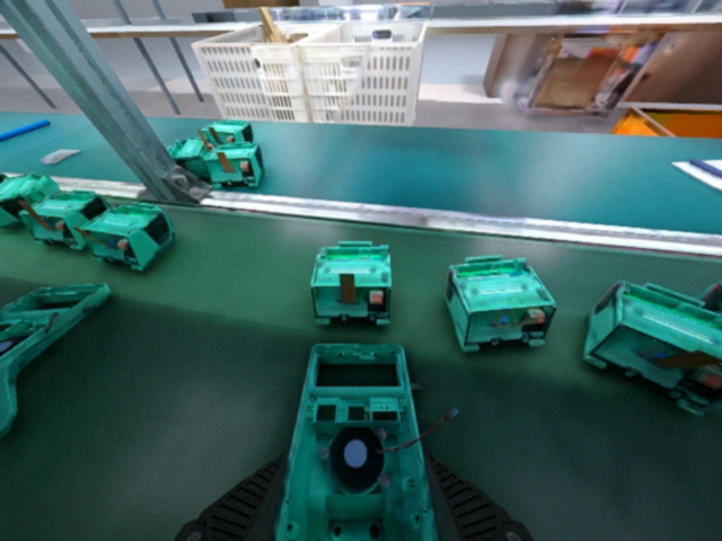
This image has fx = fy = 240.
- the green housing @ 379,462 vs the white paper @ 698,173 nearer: The green housing
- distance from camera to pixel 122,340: 23.7 centimeters
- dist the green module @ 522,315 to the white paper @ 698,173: 46.2 centimeters
